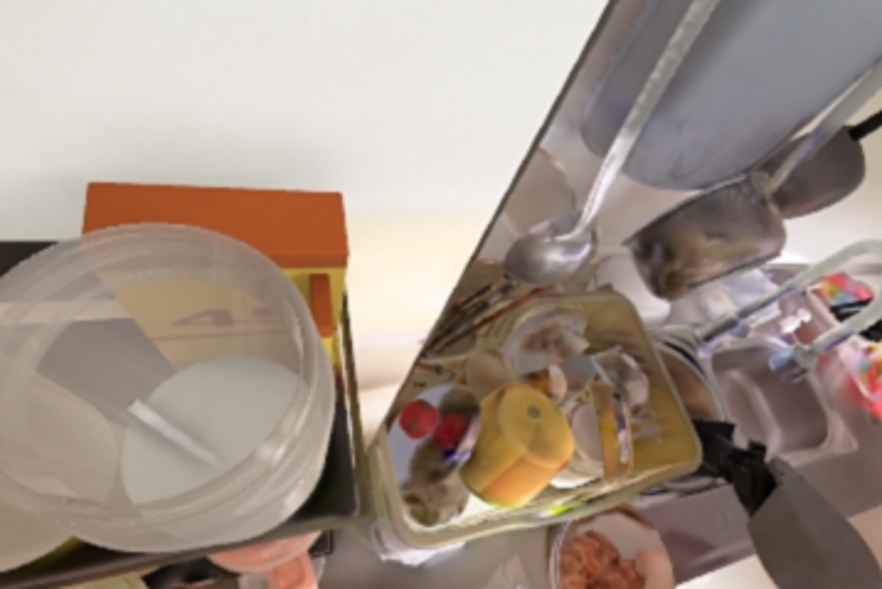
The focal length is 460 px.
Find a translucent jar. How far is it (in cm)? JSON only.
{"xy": [87, 343], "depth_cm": 12.0}
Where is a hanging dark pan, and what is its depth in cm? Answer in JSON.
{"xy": [846, 166], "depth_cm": 48.0}
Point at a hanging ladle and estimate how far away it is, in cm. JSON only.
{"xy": [545, 257], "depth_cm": 38.2}
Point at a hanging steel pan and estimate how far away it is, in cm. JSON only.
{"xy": [713, 218], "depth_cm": 45.1}
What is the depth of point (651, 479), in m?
0.607
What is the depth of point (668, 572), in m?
0.674
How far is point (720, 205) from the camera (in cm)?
45.0
